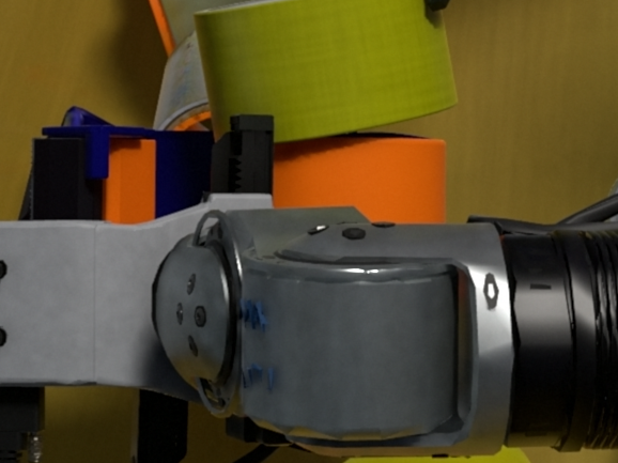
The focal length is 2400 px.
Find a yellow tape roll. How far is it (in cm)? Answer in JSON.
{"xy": [322, 77], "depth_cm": 79.1}
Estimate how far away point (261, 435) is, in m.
0.690
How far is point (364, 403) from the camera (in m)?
0.593
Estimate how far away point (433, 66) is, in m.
0.810
